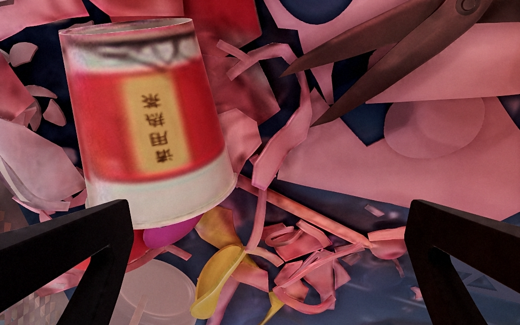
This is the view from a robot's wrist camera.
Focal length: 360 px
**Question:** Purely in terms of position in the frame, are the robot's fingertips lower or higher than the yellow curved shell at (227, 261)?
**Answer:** higher

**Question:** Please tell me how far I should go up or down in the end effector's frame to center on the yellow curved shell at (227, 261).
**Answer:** down: 11.7 cm

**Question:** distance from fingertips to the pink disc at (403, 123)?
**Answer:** 12.8 cm

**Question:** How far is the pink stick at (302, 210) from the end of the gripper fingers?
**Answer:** 13.3 cm

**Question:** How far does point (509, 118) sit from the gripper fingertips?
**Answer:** 16.2 cm

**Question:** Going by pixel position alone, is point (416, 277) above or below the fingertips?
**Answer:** below

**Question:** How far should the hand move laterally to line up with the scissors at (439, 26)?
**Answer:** right: 7.9 cm

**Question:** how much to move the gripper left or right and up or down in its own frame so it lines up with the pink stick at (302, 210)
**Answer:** right: 2.5 cm and down: 6.9 cm

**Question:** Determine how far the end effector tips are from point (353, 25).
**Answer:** 11.8 cm

